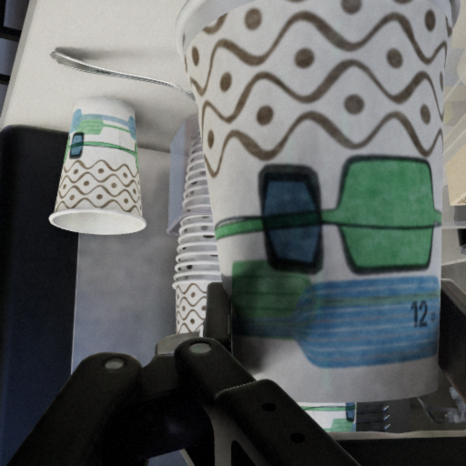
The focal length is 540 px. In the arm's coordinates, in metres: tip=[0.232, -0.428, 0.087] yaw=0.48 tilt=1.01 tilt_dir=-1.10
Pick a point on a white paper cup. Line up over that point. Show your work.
White paper cup: pixel (84, 180)
Going straight down, the gripper lands at: (307, 6)
Gap right in the image ≈ -0.152 m
Gap up in the image ≈ -0.285 m
Image right, in the arm's axes = (cos(yaw), sin(yaw)) = (cos(0.48), sin(0.48)) = (0.887, 0.462)
Image up, in the arm's axes = (-sin(yaw), cos(yaw)) = (-0.462, 0.887)
Move = gap right · image right + gap up · image up = -0.152 · (0.887, 0.462) + (-0.285) · (-0.462, 0.887) = (-0.003, -0.323) m
Target = tip + move = (0.232, -0.428) + (-0.003, -0.323) = (0.229, -0.751) m
Length of the move = √((-0.003)² + (-0.323)²) = 0.323 m
Lined up before the move (within 0.02 m)? 0.323 ≥ 0.02, so no
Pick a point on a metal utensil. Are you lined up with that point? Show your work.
Metal utensil: pixel (85, 68)
Going straight down, the gripper lands at: (307, 6)
Gap right in the image ≈ -0.140 m
Gap up in the image ≈ -0.223 m
Image right, in the arm's axes = (cos(yaw), sin(yaw)) = (cos(0.48), sin(0.48)) = (0.887, 0.462)
Image up, in the arm's axes = (-sin(yaw), cos(yaw)) = (-0.462, 0.887)
Move = gap right · image right + gap up · image up = -0.140 · (0.887, 0.462) + (-0.223) · (-0.462, 0.887) = (-0.021, -0.262) m
Target = tip + move = (0.232, -0.428) + (-0.021, -0.262) = (0.211, -0.690) m
Length of the move = √((-0.021)² + (-0.262)²) = 0.263 m
Lined up (within 0.02 m)? 0.263 ≥ 0.02, so no
